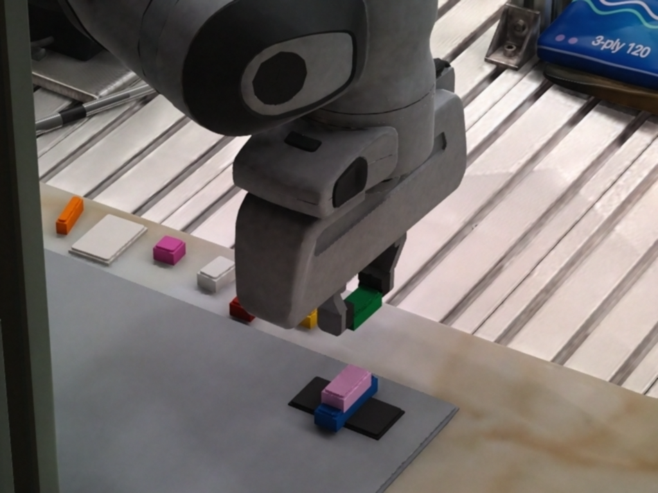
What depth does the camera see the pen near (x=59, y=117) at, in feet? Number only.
5.8
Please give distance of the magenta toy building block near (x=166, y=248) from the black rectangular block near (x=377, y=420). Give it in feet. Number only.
0.7
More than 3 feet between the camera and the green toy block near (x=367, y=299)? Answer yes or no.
Yes
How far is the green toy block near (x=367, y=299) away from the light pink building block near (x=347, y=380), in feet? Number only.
0.2
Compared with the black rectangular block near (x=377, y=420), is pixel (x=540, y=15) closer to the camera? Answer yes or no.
No
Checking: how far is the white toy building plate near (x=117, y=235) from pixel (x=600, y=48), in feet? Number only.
1.3
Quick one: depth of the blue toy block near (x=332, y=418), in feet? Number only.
4.8
